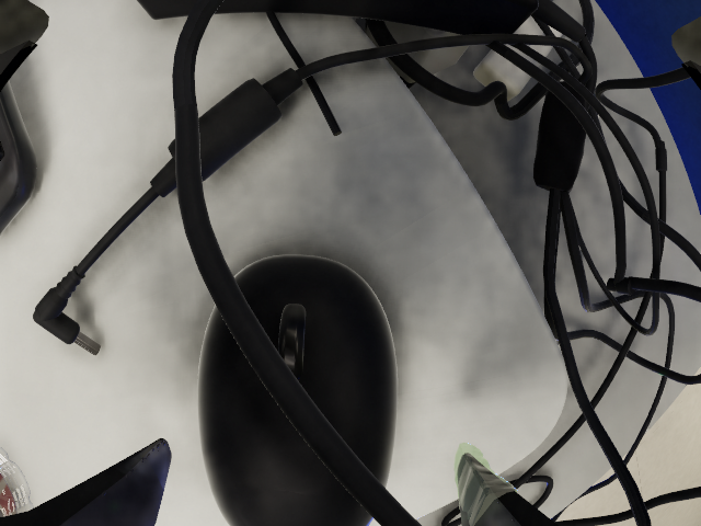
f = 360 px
Estimate the sideways and vertical offset of the black power cable seen at [251, 102] from the gripper's line of sight. Report lengths in cm. -> left by 1.5, then up by 10.1
Relative to my gripper, is point [135, 132] on the left or the right? -> left
How far to the left or right of where the gripper is pointing is point [49, 121]? Report lengths in cm. -> left by 10.8
